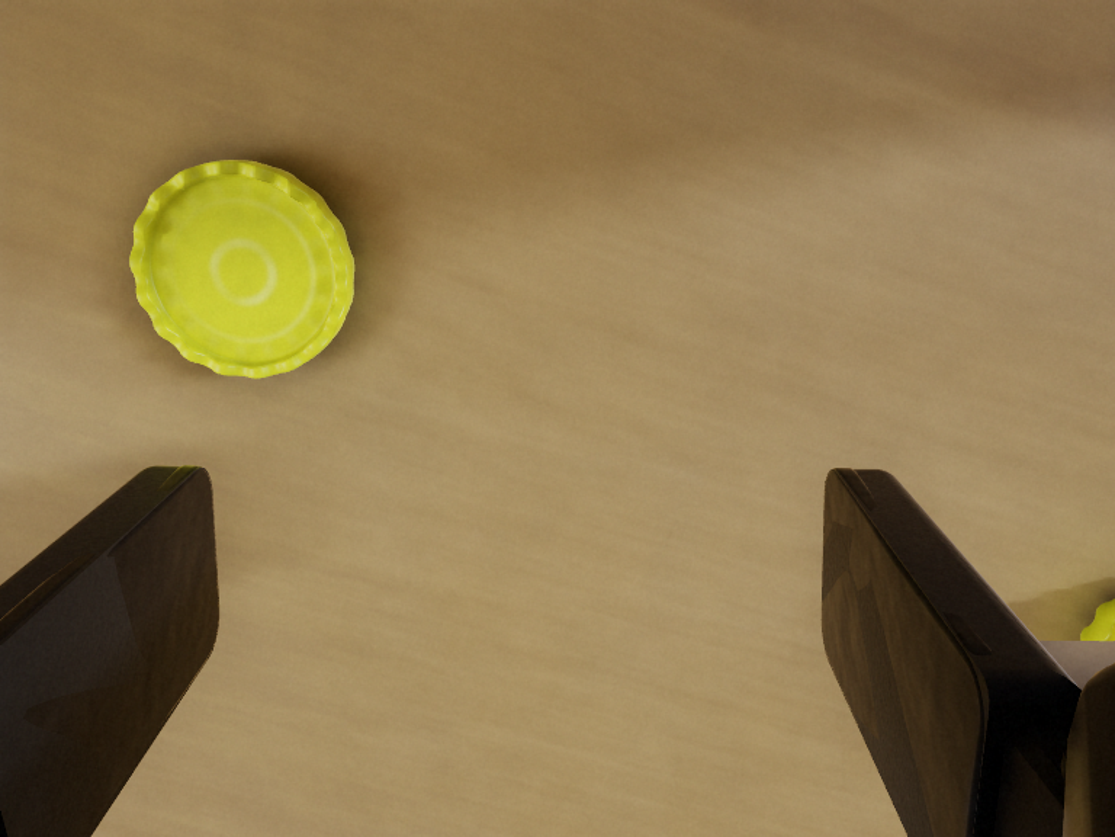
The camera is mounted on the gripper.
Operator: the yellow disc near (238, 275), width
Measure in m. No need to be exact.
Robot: Something like 0.03 meters.
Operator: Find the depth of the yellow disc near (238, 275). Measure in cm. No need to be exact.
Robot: It's roughly 13 centimeters from the lens.
